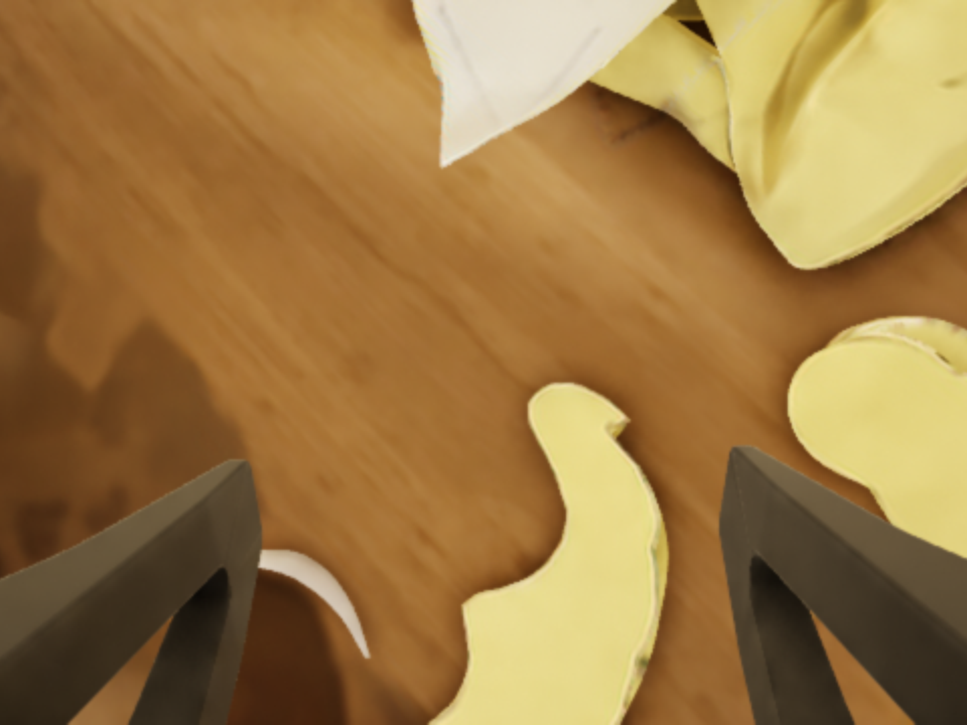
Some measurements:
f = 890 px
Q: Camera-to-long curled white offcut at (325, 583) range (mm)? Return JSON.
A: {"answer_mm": 282}
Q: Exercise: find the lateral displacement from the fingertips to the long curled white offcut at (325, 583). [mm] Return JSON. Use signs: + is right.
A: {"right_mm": -54}
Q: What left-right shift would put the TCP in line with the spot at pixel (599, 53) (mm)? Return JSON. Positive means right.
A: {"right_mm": 25}
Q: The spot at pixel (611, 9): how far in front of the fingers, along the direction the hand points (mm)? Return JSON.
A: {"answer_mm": 134}
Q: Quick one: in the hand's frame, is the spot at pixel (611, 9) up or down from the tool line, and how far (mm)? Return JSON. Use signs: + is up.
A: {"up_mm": 41}
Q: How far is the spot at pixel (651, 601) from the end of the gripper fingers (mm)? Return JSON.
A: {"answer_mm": 151}
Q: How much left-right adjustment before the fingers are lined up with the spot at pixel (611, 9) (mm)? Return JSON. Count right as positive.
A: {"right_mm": 28}
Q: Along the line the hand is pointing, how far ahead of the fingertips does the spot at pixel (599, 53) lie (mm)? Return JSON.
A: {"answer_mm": 130}
